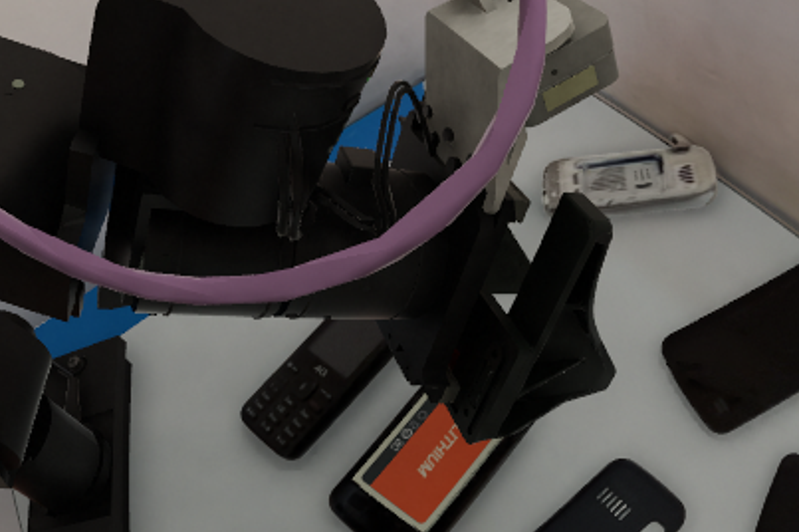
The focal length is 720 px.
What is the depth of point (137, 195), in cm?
20.1
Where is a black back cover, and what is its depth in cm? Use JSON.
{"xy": [722, 376], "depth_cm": 36.6}
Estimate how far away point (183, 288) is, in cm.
15.4
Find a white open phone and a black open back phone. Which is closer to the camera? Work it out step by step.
White open phone: at (692, 173), depth: about 45.7 cm
Black open back phone: at (371, 511), depth: about 36.3 cm
Depths: 36.3 < 45.7
Closer to the camera: black open back phone
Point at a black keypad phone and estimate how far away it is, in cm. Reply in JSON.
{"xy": [326, 360], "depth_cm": 43.5}
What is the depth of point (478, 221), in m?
0.236
